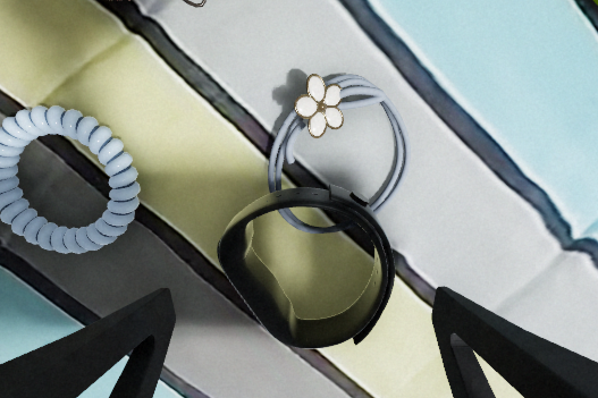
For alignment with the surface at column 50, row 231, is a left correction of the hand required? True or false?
true
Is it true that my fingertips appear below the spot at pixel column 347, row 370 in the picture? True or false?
false
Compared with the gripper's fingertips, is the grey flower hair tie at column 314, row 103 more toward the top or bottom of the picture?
top
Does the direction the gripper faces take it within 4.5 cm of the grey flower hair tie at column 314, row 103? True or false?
false
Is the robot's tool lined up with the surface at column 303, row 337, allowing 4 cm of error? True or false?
true
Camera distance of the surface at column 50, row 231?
12.0 cm
